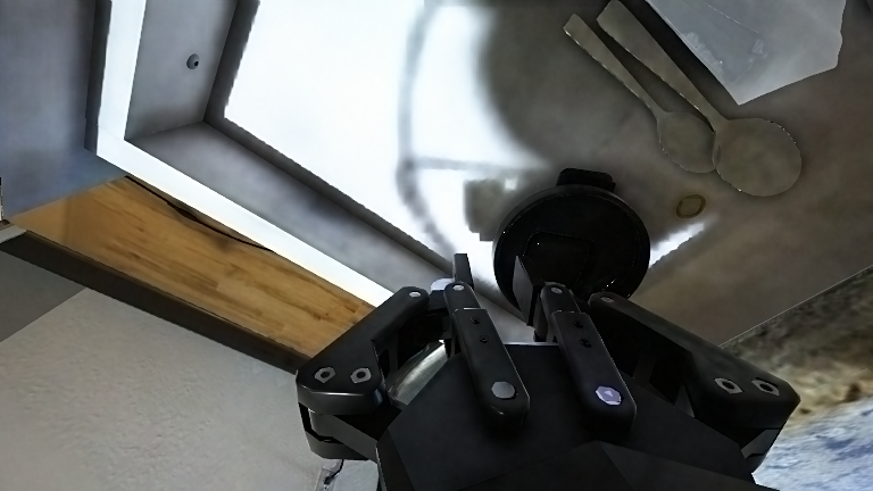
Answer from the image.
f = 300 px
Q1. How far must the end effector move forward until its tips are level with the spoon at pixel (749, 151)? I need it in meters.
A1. 0.03 meters.

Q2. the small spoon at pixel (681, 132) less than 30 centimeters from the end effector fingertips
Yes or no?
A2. Yes.

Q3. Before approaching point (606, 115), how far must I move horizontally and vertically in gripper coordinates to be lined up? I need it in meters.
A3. Right: 0.07 meters / up: 0.08 meters.

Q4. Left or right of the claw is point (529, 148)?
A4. Right.

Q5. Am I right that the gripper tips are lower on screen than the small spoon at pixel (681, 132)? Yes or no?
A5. Yes.

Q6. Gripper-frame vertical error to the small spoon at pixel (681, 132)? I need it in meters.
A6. Up: 0.07 meters.

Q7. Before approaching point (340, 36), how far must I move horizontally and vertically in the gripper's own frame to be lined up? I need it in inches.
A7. Left: 3 inches / up: 5 inches.

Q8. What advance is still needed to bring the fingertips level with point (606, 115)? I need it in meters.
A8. 0.03 meters.

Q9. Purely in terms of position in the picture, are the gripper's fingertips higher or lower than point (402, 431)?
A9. Higher.

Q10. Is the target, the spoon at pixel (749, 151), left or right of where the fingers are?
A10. Right.

